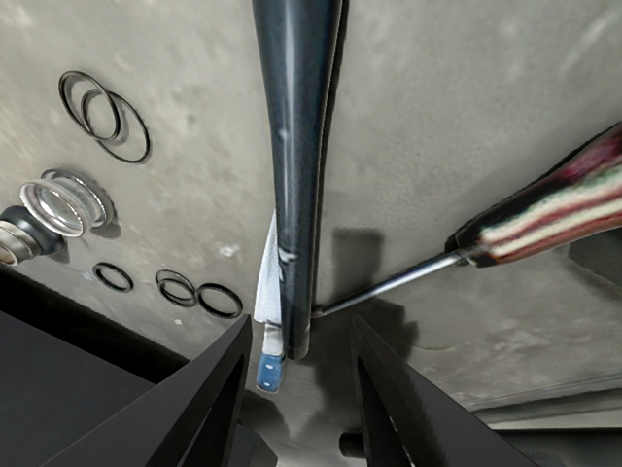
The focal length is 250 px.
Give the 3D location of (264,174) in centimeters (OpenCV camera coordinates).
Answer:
(-2.6, -3.3, 13.7)

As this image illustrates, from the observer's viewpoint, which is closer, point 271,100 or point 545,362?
point 271,100

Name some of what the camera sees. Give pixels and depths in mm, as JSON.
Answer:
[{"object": "silver flanged ring", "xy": [33, 193], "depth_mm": 162}, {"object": "long black tube", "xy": [297, 71], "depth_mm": 81}, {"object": "screwdriver", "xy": [582, 196], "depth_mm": 87}, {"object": "thin dark ring", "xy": [217, 287], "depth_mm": 201}]

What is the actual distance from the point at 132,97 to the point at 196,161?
0.137 ft

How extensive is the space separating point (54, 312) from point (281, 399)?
1.025ft

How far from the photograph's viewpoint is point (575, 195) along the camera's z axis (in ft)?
0.29

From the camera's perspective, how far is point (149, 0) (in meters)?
0.10

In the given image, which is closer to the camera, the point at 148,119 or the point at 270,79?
the point at 270,79

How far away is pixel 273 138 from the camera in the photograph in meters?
0.10

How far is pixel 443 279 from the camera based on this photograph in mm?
152

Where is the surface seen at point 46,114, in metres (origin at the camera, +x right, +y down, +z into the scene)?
(-0.155, -0.070, 0.144)

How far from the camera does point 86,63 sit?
0.12 m

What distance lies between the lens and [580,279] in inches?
5.22

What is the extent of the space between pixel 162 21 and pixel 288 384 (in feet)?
1.08

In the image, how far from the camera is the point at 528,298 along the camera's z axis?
14.7 centimetres

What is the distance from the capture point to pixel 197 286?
21.3 cm

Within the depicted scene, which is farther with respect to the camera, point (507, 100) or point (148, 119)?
point (148, 119)
